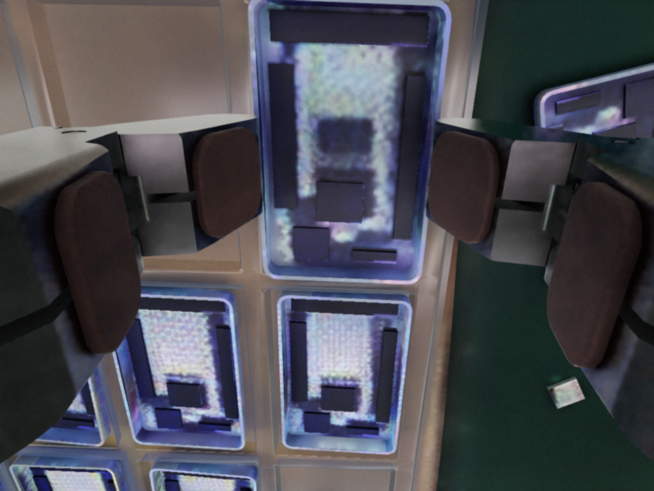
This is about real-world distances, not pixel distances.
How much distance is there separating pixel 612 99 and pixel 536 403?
0.17 metres

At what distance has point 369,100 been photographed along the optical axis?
14.4 centimetres

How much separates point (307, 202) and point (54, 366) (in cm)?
11.1

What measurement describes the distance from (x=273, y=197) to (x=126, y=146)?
0.07m

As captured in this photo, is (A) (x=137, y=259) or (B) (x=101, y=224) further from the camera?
(A) (x=137, y=259)

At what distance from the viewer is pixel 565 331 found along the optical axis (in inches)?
2.84

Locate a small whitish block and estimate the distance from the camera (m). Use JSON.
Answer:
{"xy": [563, 394], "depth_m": 0.236}

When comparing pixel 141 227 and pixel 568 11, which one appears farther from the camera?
pixel 568 11

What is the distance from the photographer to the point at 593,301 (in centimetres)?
6.3

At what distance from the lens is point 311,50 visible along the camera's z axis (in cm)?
13.8

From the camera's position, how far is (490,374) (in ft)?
0.77

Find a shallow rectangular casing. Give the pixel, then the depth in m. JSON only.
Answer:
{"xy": [157, 372], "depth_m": 0.222}

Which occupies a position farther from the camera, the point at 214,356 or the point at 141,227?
the point at 214,356

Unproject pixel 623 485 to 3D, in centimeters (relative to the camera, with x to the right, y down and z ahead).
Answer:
(19.9, 16.1, 26.6)

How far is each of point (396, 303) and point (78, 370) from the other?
0.470 feet

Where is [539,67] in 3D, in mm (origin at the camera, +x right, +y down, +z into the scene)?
(91, -76, 171)

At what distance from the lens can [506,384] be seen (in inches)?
9.37

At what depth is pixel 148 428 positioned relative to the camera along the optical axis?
23.9 cm

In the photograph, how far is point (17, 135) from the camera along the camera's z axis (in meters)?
0.09
